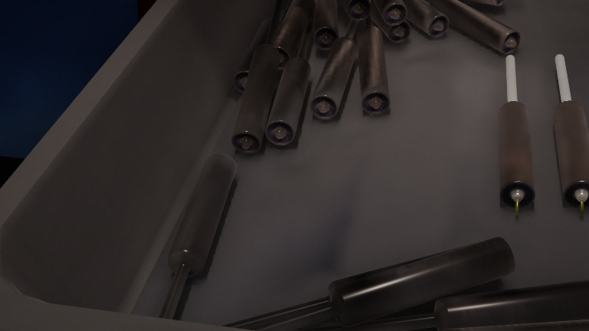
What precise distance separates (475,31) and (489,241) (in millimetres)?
147

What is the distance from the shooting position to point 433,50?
0.32 metres

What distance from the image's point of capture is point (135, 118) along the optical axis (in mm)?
223

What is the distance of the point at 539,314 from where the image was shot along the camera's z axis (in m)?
0.19

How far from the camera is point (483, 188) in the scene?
24.2cm

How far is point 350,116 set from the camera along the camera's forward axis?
0.28 metres

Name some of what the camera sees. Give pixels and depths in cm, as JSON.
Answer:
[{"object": "dark metallic cylinder", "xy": [405, 291], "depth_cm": 18.6}]

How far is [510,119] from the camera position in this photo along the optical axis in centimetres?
25.5

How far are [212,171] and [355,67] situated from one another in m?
0.10

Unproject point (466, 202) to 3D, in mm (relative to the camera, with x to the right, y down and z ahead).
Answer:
(54, 12, 236)

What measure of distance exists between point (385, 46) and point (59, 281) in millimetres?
187

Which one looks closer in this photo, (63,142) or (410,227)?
(63,142)

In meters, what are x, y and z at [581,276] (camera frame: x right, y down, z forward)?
(0.080, 0.031, 0.208)

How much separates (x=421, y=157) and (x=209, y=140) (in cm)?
7.4

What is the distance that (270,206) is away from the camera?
0.24m

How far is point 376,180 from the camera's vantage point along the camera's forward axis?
0.811 feet

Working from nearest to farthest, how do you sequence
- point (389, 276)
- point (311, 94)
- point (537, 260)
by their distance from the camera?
point (389, 276)
point (537, 260)
point (311, 94)

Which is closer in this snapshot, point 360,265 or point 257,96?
point 360,265
